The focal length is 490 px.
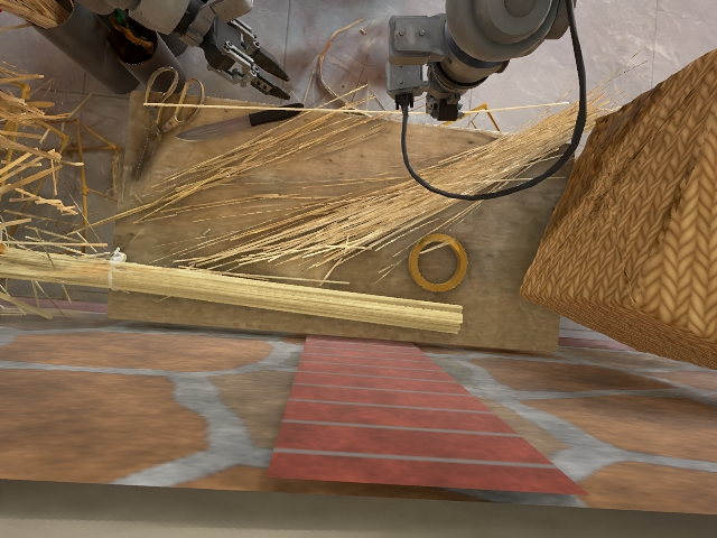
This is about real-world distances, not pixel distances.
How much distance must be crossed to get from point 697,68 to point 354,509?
0.638 meters

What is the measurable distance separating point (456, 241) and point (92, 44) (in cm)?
85.6

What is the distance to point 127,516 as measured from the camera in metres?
0.279

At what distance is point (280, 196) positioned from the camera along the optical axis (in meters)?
0.864

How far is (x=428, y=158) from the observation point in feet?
2.880

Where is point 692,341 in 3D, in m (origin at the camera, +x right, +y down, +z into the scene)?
(0.380, 0.082, 0.556)

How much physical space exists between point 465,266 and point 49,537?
28.61 inches

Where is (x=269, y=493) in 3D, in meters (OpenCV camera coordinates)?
(-0.058, 0.147, 0.321)

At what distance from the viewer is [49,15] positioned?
3.028 ft

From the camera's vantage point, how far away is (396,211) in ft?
2.883

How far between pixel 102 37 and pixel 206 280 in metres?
0.628

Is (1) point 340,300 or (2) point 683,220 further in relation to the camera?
(1) point 340,300

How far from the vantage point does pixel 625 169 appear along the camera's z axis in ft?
2.143

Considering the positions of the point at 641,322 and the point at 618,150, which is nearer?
the point at 641,322

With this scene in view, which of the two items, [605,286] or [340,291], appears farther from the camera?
[340,291]

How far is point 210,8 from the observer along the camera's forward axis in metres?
0.572

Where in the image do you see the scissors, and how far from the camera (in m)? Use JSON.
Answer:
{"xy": [157, 112], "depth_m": 0.848}

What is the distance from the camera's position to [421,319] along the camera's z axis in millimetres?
857
